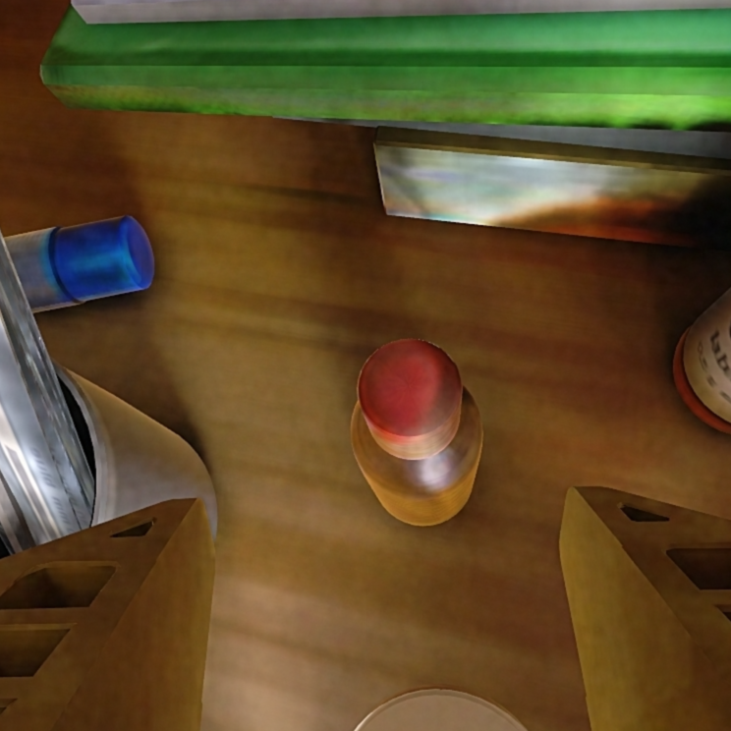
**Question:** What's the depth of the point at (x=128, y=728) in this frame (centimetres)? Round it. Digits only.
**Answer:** 6

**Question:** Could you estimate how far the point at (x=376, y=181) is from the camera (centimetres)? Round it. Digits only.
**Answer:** 24

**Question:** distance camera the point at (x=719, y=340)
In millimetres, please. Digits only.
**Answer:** 176

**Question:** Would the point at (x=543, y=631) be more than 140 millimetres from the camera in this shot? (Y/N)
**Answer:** Y

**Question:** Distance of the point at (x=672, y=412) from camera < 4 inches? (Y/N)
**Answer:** N

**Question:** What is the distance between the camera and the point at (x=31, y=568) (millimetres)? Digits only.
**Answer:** 72

